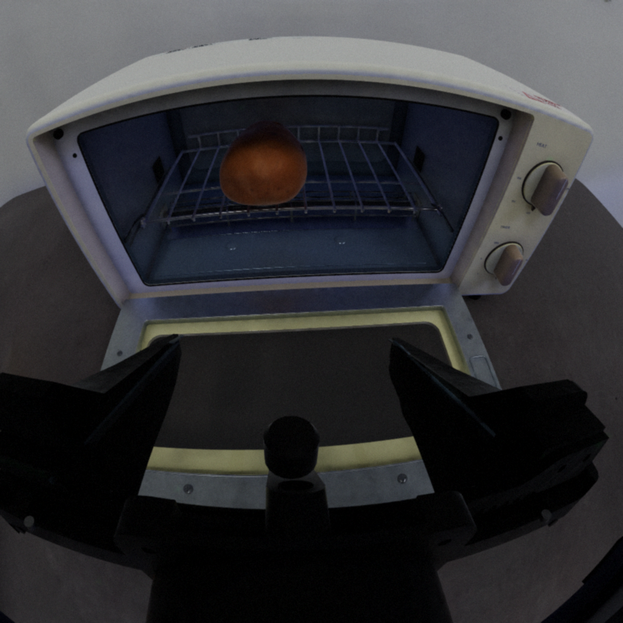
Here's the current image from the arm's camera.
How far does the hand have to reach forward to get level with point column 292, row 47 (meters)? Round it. 0.11 m along the approach axis.
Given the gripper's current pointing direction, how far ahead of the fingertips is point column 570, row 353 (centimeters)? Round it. Looks like 7 cm.
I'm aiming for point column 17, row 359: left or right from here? My answer: left.
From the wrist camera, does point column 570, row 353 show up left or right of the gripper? Right for point column 570, row 353.
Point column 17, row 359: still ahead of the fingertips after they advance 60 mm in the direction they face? Yes
